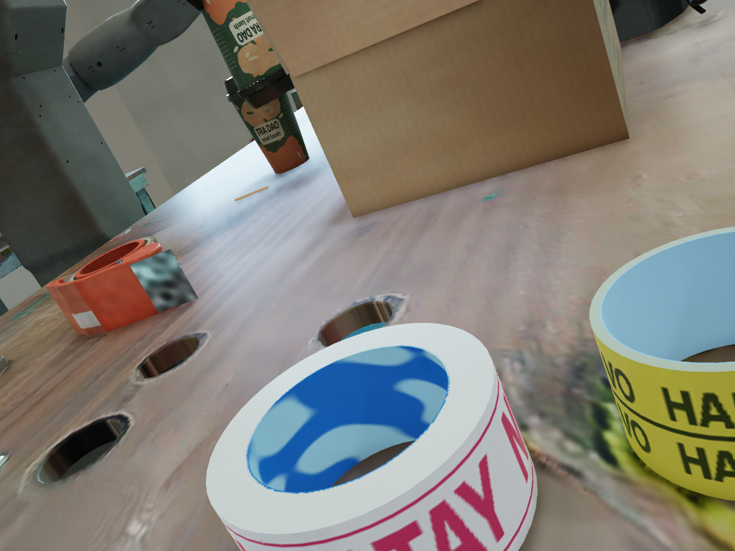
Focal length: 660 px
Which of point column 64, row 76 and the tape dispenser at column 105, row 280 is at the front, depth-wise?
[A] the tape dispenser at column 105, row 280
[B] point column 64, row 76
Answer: A
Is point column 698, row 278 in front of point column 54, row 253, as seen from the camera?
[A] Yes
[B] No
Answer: A
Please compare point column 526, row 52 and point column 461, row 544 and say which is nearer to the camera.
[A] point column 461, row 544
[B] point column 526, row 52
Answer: A
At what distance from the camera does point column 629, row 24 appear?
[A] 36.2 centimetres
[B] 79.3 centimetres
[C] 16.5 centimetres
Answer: B
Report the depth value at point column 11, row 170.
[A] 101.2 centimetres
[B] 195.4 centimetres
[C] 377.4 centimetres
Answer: A
